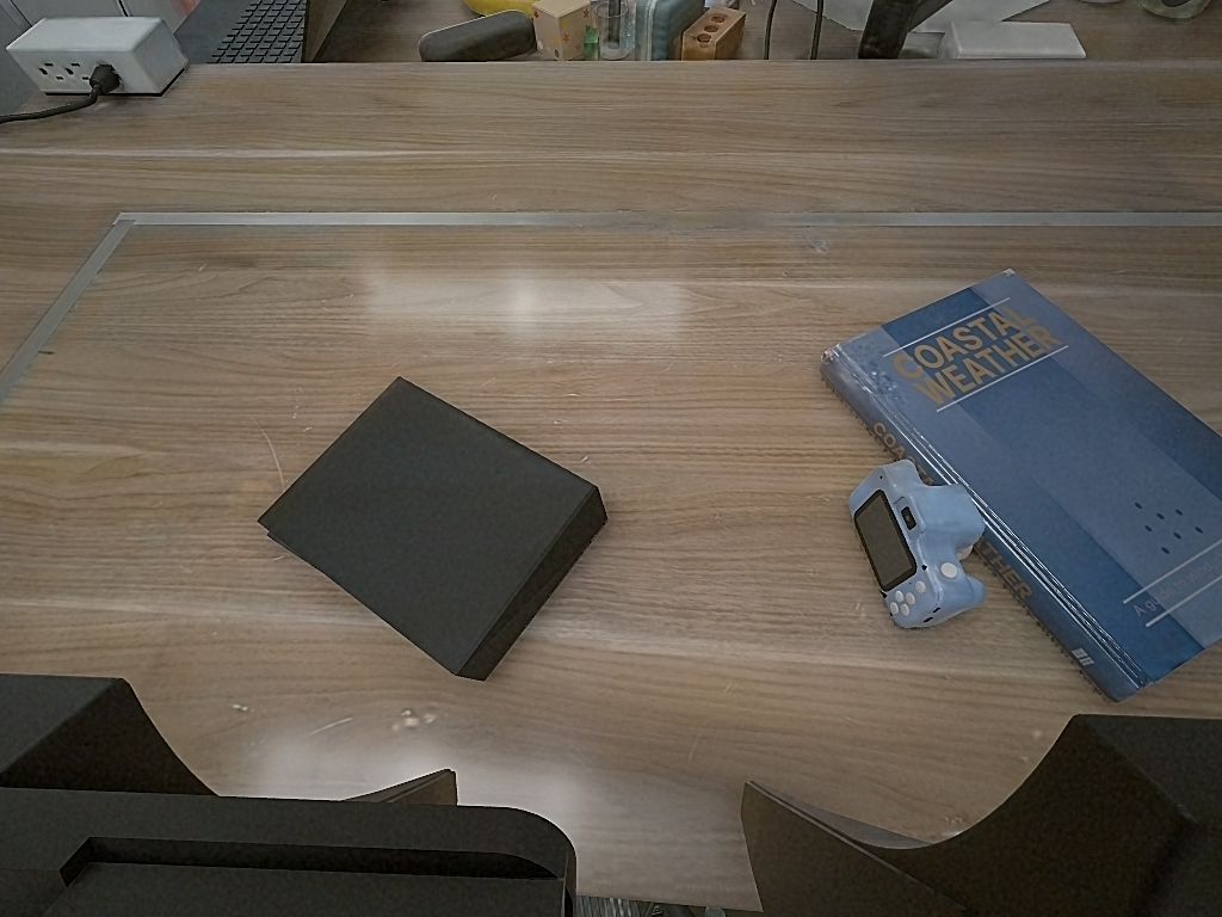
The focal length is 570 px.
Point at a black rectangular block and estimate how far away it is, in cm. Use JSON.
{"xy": [434, 519], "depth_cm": 32.5}
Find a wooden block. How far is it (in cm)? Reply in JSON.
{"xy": [720, 29], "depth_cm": 69.9}
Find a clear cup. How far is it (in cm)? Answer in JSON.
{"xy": [615, 23], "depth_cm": 70.8}
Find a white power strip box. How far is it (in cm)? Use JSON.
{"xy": [96, 51], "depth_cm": 58.3}
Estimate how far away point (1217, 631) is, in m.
0.285
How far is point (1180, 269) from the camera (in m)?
0.440
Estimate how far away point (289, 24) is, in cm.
78.5
